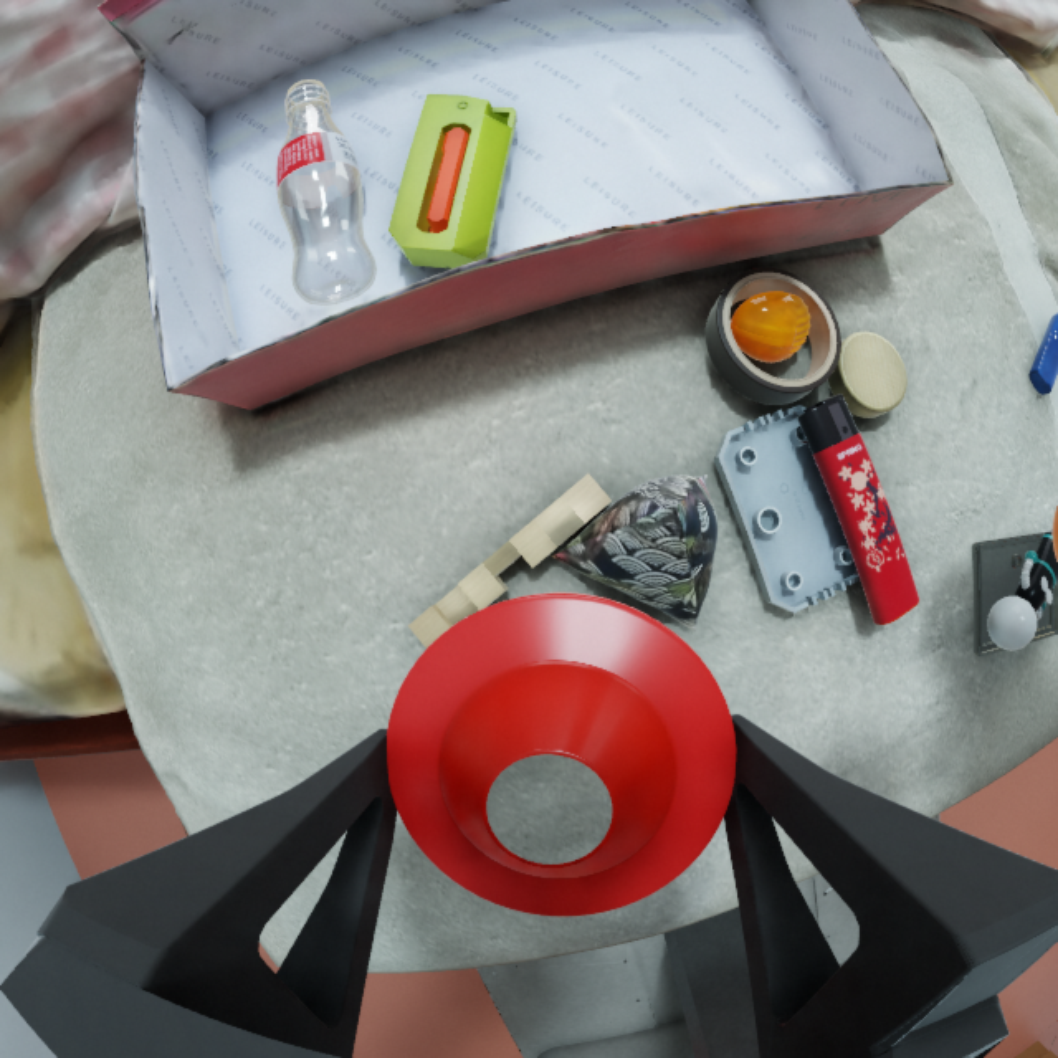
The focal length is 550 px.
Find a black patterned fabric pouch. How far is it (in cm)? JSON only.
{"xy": [660, 548], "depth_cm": 15.0}
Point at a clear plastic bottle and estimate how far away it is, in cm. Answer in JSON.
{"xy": [318, 273], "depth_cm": 16.0}
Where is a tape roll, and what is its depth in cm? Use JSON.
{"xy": [825, 354], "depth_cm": 17.1}
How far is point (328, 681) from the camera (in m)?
0.191
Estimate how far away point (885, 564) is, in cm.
16.3
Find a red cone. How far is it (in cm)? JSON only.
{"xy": [519, 676], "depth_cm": 9.6}
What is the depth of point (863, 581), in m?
0.168
